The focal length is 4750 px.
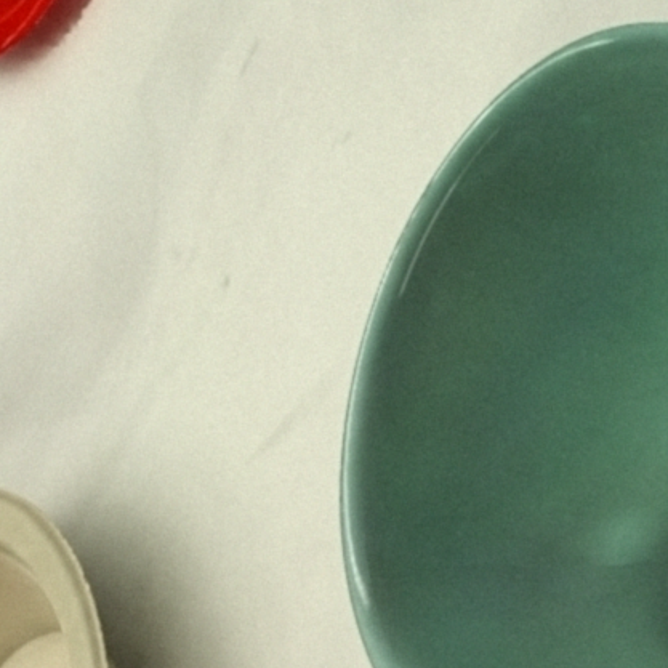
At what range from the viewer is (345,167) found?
4.077 feet

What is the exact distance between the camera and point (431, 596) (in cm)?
105.8

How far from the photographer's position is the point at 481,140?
105.4cm

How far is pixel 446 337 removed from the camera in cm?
107.3

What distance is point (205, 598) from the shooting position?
4.124ft

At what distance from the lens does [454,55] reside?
121.4cm

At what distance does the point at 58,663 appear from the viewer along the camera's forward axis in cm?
130.4

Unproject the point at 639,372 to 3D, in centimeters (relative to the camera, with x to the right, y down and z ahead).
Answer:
(7.0, 0.9, 108.6)

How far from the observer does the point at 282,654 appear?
1.225 metres

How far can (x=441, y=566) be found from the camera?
3.489ft
